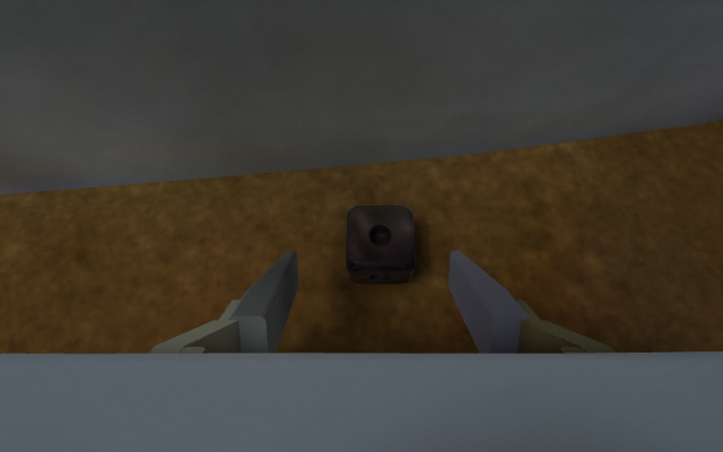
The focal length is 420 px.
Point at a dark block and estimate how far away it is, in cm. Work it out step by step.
Location: (380, 240)
Opposite edges: (380, 205), (380, 284)
Size in the image = 284 - 205 = 79 px
Actual size ≈ 4.5 cm
Depth = focal length × actual size / size in the image = 420 × 4.5 / 79 = 23.9 cm
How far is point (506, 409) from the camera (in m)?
0.077
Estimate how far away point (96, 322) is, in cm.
24.1
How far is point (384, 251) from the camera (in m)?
0.216
